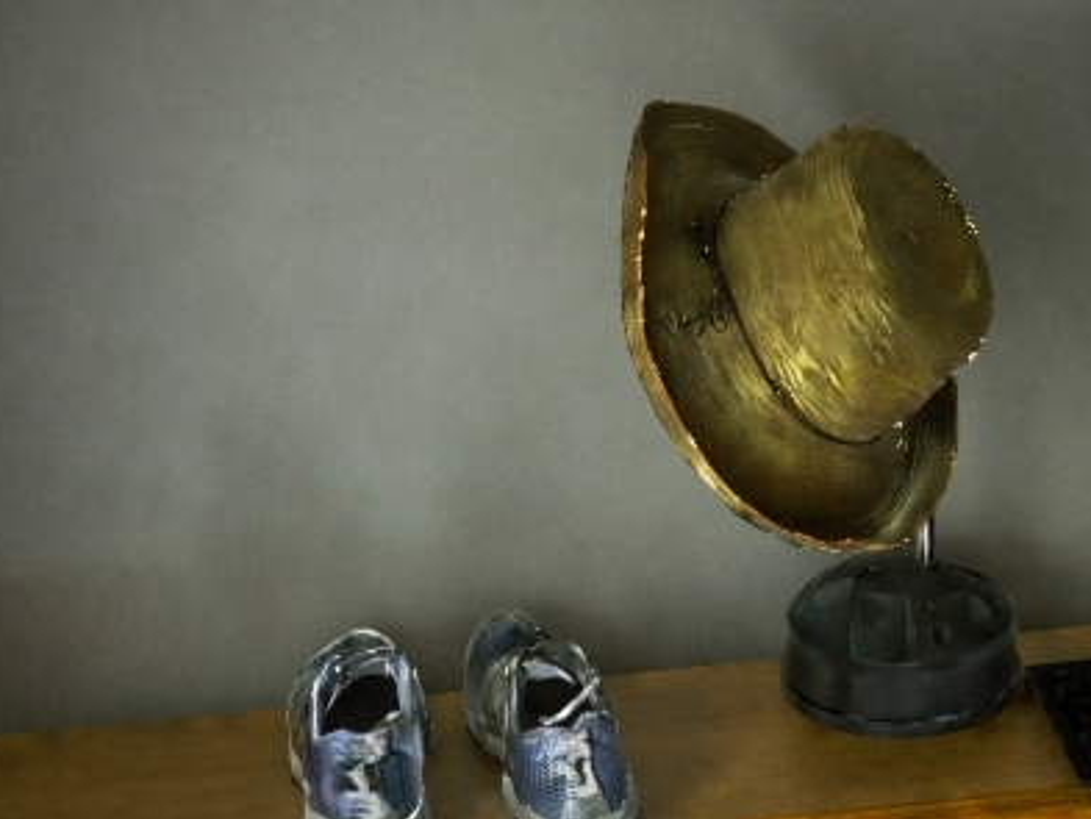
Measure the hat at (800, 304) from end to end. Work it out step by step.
Real size ≈ 23.6 cm
Opposite edges: (772, 535), (822, 136)
Apparent size = √((822 - 772)² + (535 - 136)²) = 402 px
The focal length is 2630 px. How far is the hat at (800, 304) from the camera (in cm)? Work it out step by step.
Depth = focal length × real size / apparent size = 2630 × 23.6 / 402 = 154.4 cm
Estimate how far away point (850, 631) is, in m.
1.879
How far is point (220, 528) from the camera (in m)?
1.891
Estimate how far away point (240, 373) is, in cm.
183.6
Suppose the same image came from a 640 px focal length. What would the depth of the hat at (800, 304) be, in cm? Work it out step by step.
Depth = focal length × real size / apparent size = 640 × 23.6 / 402 = 37.6 cm
